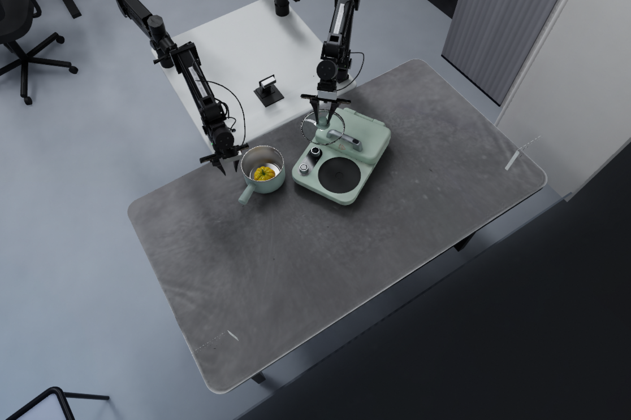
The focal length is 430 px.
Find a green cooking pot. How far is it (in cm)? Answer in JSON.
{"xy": [268, 158], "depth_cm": 167.8}
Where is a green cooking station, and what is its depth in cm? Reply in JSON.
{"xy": [324, 177], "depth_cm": 158.5}
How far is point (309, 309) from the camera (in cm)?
140.4
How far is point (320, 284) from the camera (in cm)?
144.1
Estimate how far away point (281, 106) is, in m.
1.821
